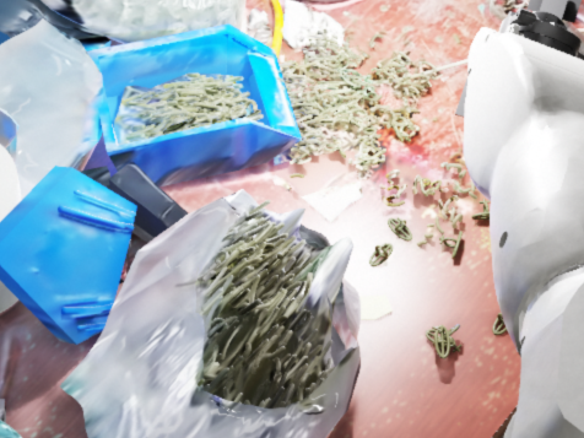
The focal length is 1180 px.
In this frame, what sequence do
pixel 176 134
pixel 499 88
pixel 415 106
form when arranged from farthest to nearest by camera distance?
pixel 415 106, pixel 176 134, pixel 499 88

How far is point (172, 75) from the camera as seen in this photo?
1187 millimetres

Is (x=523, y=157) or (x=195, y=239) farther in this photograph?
(x=195, y=239)

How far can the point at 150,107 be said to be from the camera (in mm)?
1157

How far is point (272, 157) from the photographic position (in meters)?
1.148

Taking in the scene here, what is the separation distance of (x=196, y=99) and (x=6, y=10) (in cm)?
21.5

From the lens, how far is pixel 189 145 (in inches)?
43.07

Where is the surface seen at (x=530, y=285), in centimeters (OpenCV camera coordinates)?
(12.4, 3.4, 61.8)

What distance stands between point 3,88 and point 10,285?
0.739 feet

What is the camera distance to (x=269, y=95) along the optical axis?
1151mm

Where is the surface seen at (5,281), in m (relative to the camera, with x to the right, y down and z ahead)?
(-0.230, 0.050, 0.950)

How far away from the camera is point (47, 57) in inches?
43.12

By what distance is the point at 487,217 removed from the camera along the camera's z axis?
1.122 metres

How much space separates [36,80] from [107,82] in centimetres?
9.3

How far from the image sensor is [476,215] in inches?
43.84

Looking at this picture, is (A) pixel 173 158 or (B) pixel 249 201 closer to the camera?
(B) pixel 249 201
